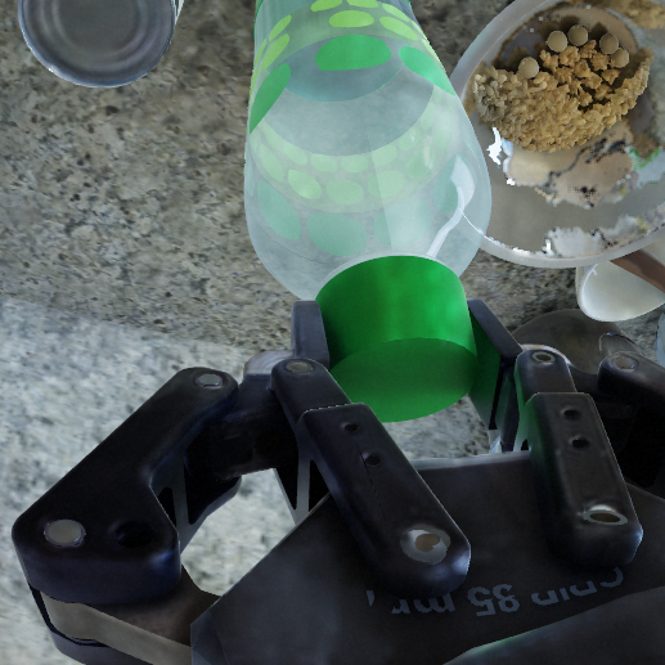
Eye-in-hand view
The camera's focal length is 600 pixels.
Q1. Between the spot at (233, 16) and the green bottle at (326, 192), which is at greater depth?
A1. The spot at (233, 16).

Q2. What's the camera's distance to the spot at (104, 546)? A rough figure will do.
A2. 0.07 meters.

Q3. Distance of the spot at (178, 193) from the lens? A rough figure will do.
A3. 0.45 meters.

